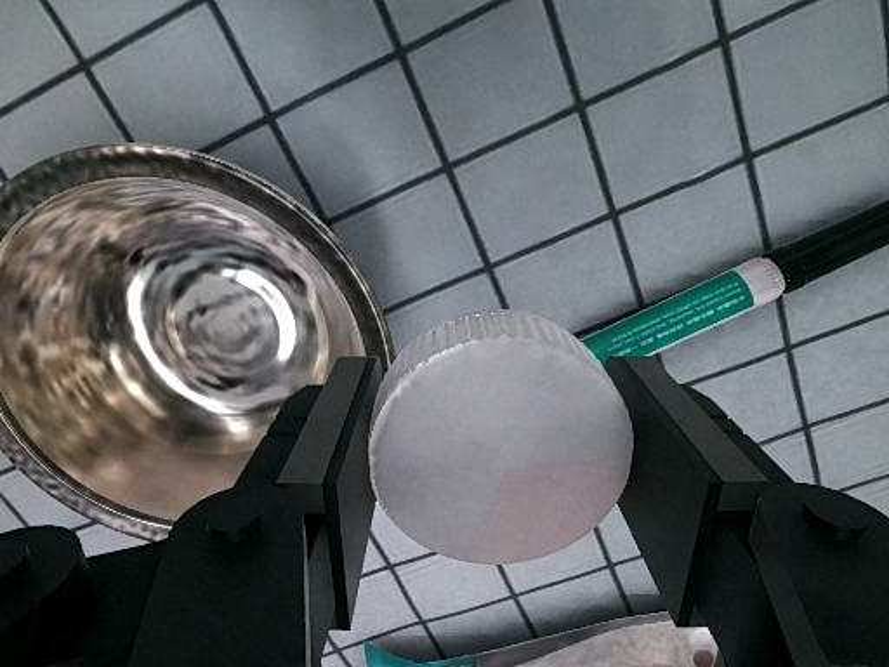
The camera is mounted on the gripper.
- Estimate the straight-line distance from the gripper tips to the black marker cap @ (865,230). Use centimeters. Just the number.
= 16.3
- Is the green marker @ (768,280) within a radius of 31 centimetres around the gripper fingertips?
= yep
